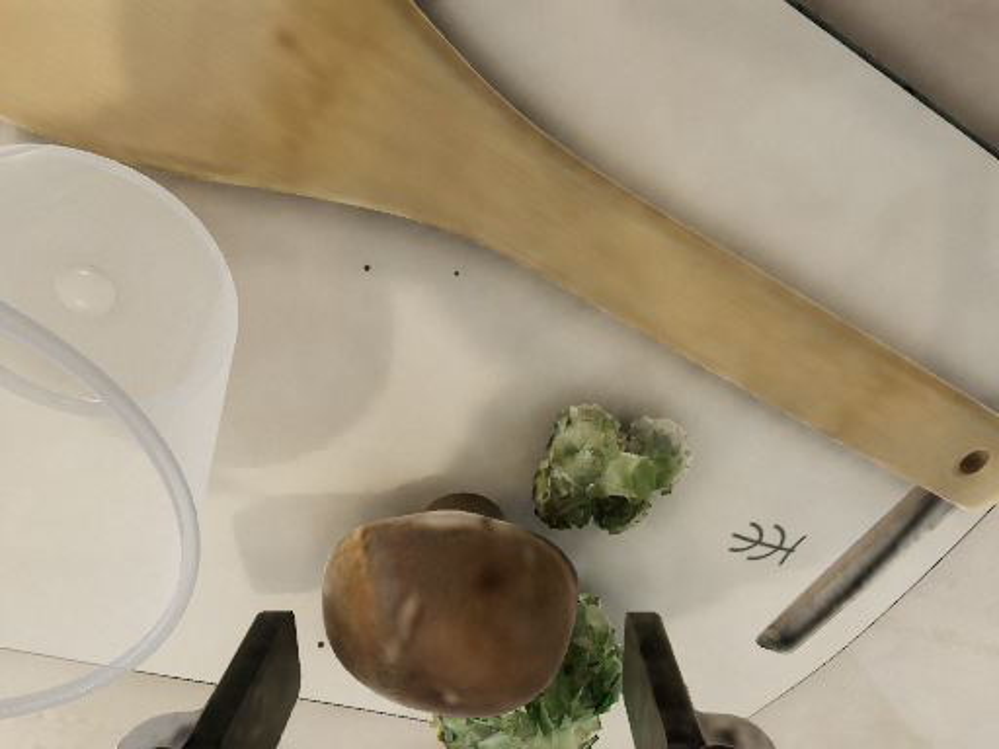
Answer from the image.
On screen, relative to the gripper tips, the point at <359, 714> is lower.
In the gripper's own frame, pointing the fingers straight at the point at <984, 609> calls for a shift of 18 cm to the right and 5 cm down.
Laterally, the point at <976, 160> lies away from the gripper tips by 11 cm to the right.
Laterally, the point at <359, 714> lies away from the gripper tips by 4 cm to the left.
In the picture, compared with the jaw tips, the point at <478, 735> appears lower.
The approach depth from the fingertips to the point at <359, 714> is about 5 cm.
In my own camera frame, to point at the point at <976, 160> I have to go up.
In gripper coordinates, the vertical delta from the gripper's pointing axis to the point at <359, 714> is 7 cm down.
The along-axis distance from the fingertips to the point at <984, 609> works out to 8 cm.
